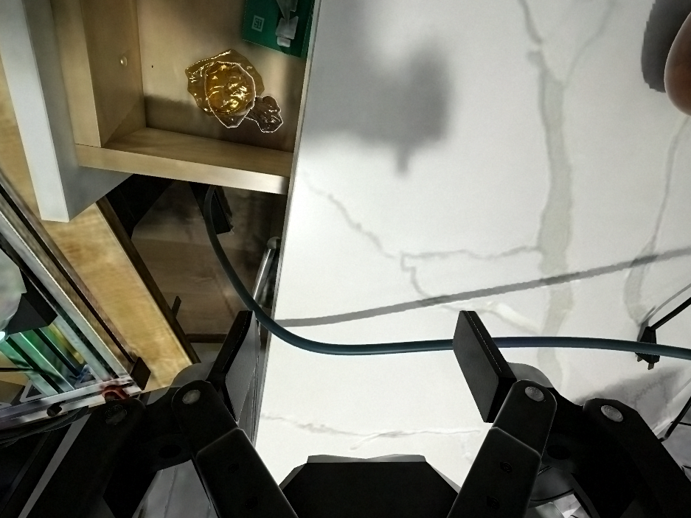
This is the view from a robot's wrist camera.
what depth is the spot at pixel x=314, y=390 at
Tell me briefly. It's roughly 32.2 centimeters from the lens.
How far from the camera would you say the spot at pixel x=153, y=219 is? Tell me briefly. Somewhere near 110.7 centimeters.
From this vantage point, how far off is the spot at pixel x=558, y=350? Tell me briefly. Its depth is about 36.3 centimeters.
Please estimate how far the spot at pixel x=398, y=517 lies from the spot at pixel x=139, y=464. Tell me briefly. It's about 7.3 centimeters.
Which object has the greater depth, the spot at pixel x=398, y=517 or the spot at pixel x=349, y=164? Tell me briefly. The spot at pixel x=349, y=164 is more distant.
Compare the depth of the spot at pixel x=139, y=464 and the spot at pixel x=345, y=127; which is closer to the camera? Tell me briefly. It's the spot at pixel x=139, y=464.
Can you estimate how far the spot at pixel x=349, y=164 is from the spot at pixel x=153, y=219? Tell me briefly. Around 112.3 centimeters, point to point.
